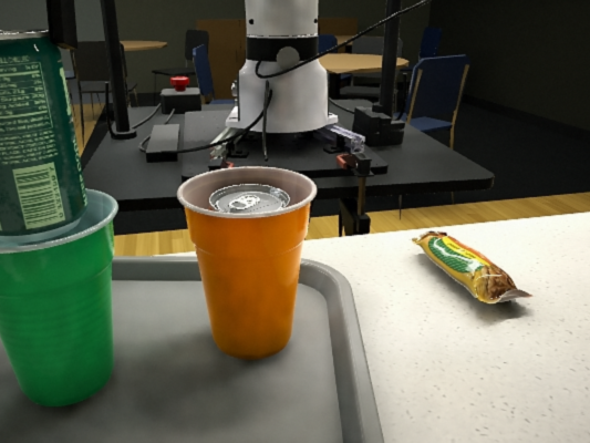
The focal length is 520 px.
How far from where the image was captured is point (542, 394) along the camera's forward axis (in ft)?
1.12

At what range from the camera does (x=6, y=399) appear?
32.2 cm

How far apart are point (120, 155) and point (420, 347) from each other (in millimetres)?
640

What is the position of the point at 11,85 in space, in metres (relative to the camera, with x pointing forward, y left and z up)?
(0.236, 0.132, 0.063)

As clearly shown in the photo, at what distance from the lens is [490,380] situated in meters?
0.35

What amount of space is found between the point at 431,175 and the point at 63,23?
0.60 m

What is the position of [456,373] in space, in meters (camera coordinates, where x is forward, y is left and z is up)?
(0.359, -0.110, -0.104)

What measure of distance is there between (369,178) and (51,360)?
53.5 centimetres

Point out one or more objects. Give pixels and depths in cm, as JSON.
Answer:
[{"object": "wrapped snack bar", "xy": [463, 269], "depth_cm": 44.9}, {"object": "orange plastic cup", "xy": [255, 271], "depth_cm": 32.5}, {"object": "green soda can", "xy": [3, 79], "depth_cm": 23.3}]

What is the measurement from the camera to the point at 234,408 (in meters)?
0.32

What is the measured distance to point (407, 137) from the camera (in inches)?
38.03

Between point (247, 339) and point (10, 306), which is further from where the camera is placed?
point (247, 339)

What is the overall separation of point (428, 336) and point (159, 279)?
0.24m

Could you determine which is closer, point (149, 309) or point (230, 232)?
point (230, 232)

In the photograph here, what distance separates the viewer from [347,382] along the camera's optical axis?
328 millimetres

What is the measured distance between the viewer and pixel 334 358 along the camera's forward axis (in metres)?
0.36

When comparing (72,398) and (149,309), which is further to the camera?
(149,309)

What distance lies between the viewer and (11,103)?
23.8 centimetres
